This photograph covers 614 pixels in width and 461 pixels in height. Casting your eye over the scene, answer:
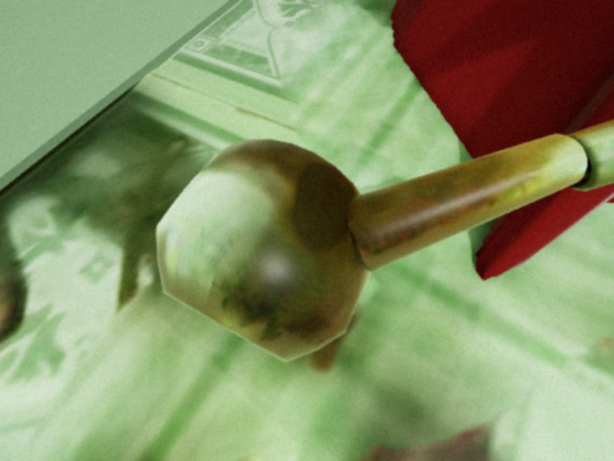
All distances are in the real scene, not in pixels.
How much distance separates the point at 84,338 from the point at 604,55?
29.9 cm

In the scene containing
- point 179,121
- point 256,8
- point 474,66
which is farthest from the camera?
point 256,8

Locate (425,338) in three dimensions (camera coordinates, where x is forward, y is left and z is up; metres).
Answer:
(0.126, -0.058, -0.053)

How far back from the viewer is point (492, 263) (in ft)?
0.429

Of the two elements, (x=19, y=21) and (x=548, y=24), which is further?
(x=19, y=21)

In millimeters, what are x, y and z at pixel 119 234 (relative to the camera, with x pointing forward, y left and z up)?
(157, 125, -3)

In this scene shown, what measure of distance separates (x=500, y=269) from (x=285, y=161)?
126 millimetres

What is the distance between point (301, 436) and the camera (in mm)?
111

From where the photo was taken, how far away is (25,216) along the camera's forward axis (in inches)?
6.52

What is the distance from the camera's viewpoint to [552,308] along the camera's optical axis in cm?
13.0

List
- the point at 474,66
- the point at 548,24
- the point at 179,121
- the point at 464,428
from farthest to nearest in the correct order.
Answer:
the point at 179,121
the point at 474,66
the point at 548,24
the point at 464,428

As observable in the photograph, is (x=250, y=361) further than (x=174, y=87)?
No

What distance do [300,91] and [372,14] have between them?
0.406 ft

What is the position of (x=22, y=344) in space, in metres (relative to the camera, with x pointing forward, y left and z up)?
(0.131, 0.161, -0.064)

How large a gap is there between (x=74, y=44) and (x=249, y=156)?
321mm

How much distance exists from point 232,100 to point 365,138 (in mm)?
116

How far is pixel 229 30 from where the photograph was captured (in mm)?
247

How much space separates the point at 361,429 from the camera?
11.2 centimetres

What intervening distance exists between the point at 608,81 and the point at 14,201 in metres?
0.358

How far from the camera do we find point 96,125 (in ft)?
0.657

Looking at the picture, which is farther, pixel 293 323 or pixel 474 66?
pixel 474 66

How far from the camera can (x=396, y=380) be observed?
0.390ft

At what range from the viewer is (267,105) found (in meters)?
0.199
